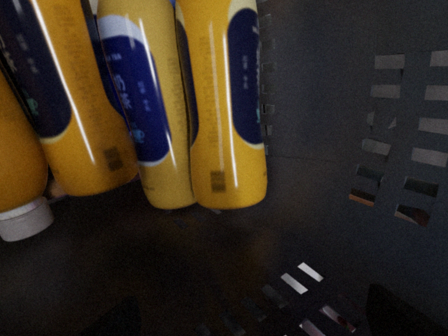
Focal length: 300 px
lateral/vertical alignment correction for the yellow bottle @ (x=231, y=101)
1.4 centimeters to the left, 4.6 centimeters up
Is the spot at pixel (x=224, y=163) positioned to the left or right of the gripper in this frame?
left
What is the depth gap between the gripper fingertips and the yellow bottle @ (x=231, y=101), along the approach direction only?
approximately 15.3 centimeters
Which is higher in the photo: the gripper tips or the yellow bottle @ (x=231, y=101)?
the yellow bottle @ (x=231, y=101)
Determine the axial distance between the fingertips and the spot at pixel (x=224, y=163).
approximately 13.9 centimeters
